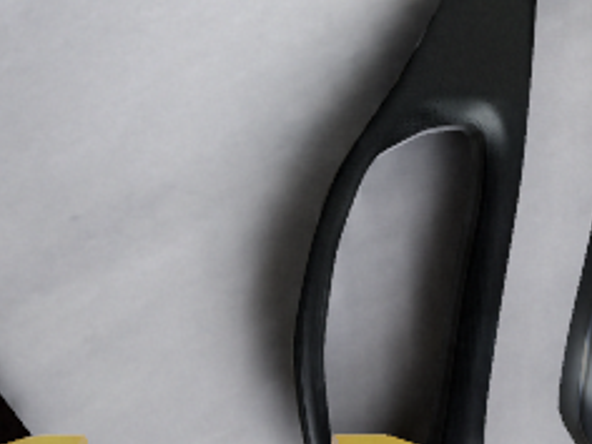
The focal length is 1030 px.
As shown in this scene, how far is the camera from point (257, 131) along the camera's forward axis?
6.25 inches

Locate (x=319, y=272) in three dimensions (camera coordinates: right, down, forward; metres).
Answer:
(0.003, 0.007, 0.146)

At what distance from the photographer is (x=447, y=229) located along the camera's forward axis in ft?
0.524

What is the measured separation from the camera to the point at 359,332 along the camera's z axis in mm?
160

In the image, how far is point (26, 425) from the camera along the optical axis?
15.8cm

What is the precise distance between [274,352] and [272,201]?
0.023 meters

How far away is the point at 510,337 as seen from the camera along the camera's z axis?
16.0 centimetres

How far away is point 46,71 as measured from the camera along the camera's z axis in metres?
0.158

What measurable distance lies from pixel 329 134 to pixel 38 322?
0.053 metres

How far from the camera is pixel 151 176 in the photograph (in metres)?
0.158

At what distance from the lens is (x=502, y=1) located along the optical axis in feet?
0.487

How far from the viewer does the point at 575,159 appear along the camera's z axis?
0.526 ft

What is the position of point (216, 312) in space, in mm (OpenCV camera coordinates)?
(-12, 14, 159)

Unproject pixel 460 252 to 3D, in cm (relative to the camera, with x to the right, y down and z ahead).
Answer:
(2.4, 0.4, 15.5)
